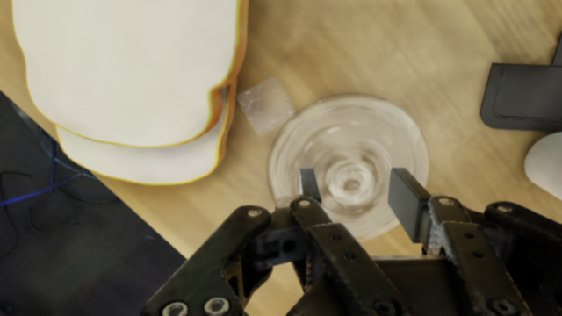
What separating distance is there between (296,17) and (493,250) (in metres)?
0.142

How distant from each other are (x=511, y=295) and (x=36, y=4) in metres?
0.202

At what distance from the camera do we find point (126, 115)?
15.5cm

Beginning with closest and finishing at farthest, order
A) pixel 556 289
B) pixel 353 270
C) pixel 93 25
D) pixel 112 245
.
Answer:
pixel 353 270 < pixel 556 289 < pixel 93 25 < pixel 112 245

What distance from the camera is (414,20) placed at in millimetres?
173

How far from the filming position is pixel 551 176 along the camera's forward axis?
17.3cm

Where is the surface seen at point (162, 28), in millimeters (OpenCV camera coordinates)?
(-53, -57, 143)

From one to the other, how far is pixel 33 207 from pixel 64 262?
0.722ft

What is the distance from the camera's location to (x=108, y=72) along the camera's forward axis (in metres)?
0.150

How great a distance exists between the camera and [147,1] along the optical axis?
0.458 ft

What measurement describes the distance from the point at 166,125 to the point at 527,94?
0.647 ft

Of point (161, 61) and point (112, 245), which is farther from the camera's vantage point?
point (112, 245)

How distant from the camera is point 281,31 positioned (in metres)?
0.177

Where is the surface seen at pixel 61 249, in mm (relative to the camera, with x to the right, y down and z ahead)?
(-749, 312, 1094)

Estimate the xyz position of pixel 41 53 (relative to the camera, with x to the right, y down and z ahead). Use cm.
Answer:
(-11.1, -4.9, 14.9)

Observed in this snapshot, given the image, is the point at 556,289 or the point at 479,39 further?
the point at 479,39

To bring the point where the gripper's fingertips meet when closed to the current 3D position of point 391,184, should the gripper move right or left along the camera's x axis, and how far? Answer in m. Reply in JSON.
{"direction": "right", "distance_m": 0.020}

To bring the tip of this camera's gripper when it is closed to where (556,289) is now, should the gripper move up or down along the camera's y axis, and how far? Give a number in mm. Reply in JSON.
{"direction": "down", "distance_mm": 27}

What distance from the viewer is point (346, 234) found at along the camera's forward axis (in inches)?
3.77

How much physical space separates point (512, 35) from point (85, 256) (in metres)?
1.286

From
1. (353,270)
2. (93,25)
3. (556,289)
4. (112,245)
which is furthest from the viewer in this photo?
(112,245)

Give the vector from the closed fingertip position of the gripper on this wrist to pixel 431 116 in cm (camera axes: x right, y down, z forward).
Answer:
(5.2, -3.8, 1.9)

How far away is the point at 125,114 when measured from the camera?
15.5cm

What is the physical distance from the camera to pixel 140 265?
1.106 metres

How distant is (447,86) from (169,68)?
0.495 feet

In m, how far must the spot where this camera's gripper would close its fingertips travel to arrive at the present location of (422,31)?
0.092

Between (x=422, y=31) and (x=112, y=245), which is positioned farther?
(x=112, y=245)
